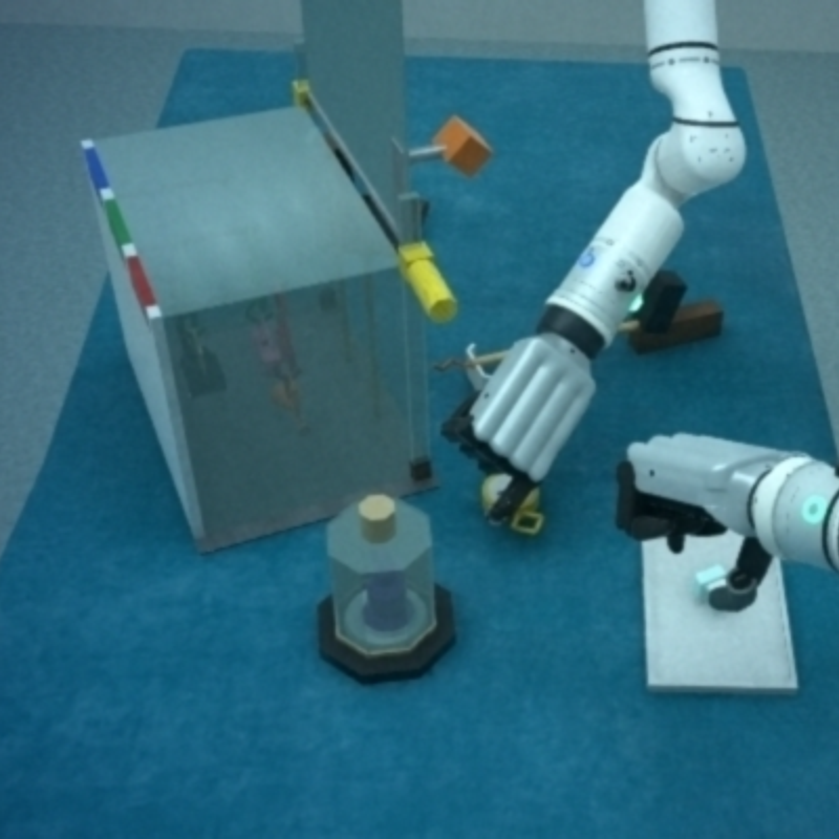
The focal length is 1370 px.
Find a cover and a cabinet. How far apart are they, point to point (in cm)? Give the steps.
Cover: at (380, 554), depth ≈ 95.3 cm
Cabinet: at (328, 319), depth ≈ 101.4 cm
Gap across the image ≈ 17.4 cm
Depth gap = 101.4 - 95.3 = 6.1 cm
Distance = √(gap across the image² + depth gap²) = √(17.4² + 6.1²) = 18.4 cm
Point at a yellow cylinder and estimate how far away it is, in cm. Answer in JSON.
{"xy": [435, 288], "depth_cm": 96.9}
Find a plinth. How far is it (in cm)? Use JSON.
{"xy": [382, 670], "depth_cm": 99.0}
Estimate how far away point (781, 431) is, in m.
1.236
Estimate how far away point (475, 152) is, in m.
0.986
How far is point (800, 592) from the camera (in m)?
1.090
